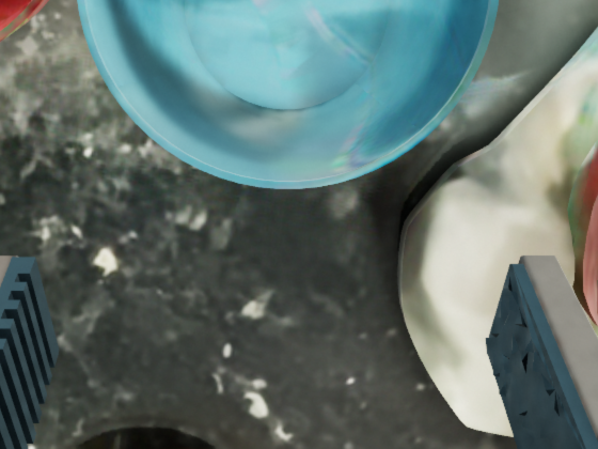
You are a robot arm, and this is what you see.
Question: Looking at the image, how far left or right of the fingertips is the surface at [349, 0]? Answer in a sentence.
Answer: To be in line with the surface at [349, 0], the fingertips should slide 0.028 meters right.

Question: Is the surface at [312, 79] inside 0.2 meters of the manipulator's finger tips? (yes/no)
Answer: yes

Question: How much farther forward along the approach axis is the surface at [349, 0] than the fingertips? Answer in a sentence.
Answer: The surface at [349, 0] lies ahead of the gripper tips, along the gripper axis, by 0.140 meters.

